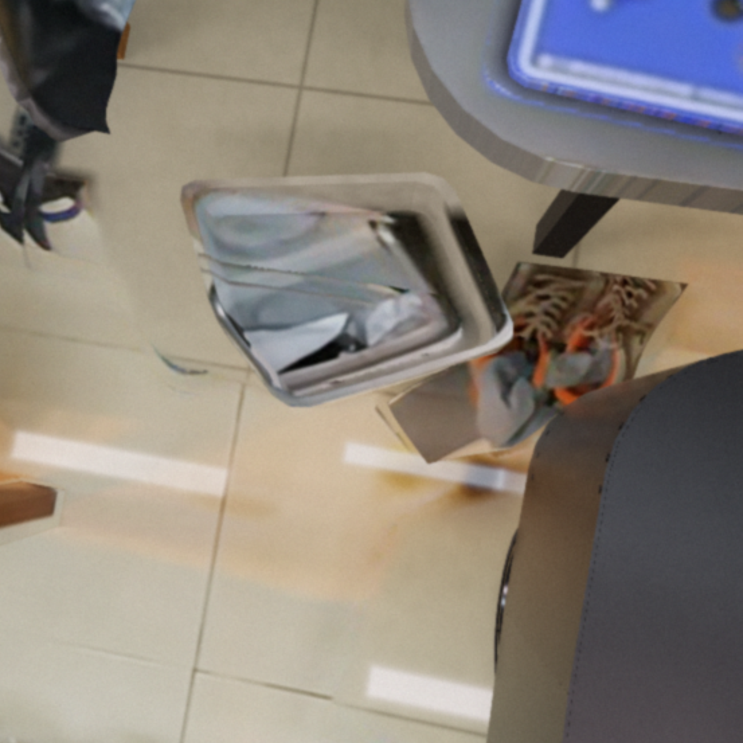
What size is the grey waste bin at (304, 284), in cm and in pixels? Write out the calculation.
Physical span ≈ 24.7 cm
Edge pixels: (211, 307), (472, 230)
Span in the image = √((472 - 211)² + (307 - 230)²) = 272 px
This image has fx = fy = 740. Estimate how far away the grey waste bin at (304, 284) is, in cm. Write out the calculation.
Depth = focal length · physical span / span in the image = 740 · 24.7 / 272 = 67.2 cm
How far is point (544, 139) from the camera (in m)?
0.235
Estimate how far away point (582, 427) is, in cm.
66.3
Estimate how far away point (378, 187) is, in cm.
69.1
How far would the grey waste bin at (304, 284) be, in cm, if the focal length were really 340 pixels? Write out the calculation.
Depth = focal length · physical span / span in the image = 340 · 24.7 / 272 = 30.9 cm
